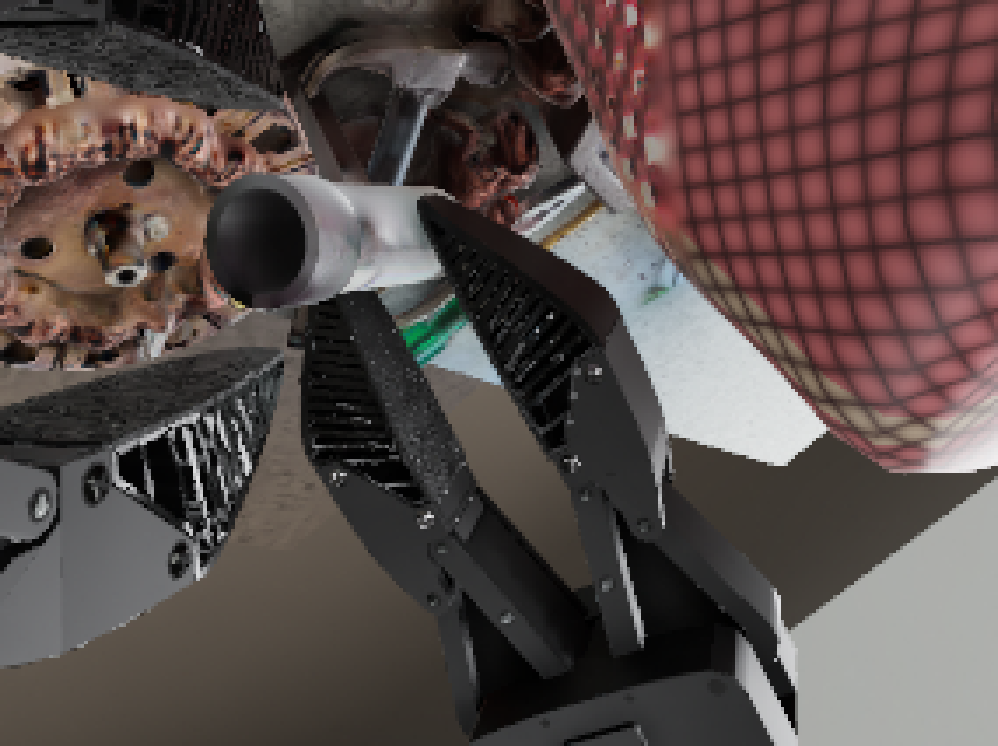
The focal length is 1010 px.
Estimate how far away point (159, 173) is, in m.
0.32
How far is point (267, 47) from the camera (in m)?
0.18
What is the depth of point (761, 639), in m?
0.26
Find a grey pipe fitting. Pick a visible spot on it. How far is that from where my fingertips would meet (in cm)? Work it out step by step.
Where the fingertips would meet: pixel (265, 229), depth ≈ 19.9 cm
Grey pipe fitting: pixel (351, 243), depth ≈ 21.2 cm
Ahead = object depth - fingertip depth = 21.2 - 19.9 = 1.3 cm
Right of the fingertips ≈ 1.3 cm
Down from the fingertips ≈ 0.2 cm
Straight-line distance = sqrt(ahead^2 + right^2 + down^2) = sqrt(1.3^2 + 1.3^2 + 0.2^2) = 1.8 cm
